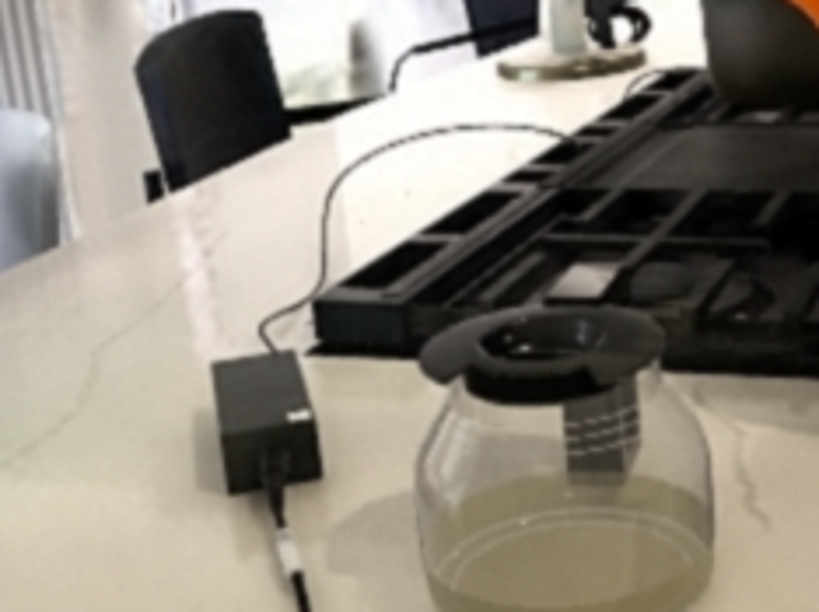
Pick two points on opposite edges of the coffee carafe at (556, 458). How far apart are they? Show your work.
True size ~ 11.4 cm
Edges: (413, 474), (706, 442)
Size in the image = sqrt((706 - 413)**2 + (474 - 442)**2) = 295 px
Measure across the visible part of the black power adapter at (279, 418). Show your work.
True size ~ 4.6 cm
Edges: (217, 429), (314, 413)
Size in the image = sqrt((314 - 217)**2 + (429 - 413)**2) = 98 px
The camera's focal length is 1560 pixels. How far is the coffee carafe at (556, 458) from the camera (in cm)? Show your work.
Depth = focal length * true size / size in the image = 1560 * 11.4 / 295 = 60.3 cm
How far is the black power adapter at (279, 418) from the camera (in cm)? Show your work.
Depth = focal length * true size / size in the image = 1560 * 4.6 / 98 = 73.2 cm
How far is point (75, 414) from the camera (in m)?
0.872
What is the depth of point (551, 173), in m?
1.220
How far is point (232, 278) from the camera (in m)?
1.112
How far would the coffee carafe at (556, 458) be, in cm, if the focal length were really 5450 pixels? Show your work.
Depth = focal length * true size / size in the image = 5450 * 11.4 / 295 = 210.6 cm
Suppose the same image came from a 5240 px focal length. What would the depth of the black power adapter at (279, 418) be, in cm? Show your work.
Depth = focal length * true size / size in the image = 5240 * 4.6 / 98 = 246.0 cm
